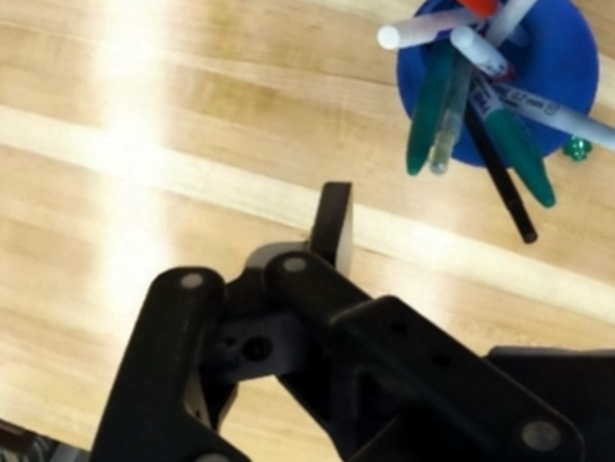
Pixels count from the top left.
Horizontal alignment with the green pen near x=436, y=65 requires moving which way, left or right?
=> With respect to the fingers, the green pen near x=436, y=65 is located on the left.
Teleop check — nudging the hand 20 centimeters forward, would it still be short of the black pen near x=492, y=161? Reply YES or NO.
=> NO.
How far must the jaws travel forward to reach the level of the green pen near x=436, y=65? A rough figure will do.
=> Along the gripper's pointing direction, the green pen near x=436, y=65 lies ahead of the fingertips by 11 centimeters.
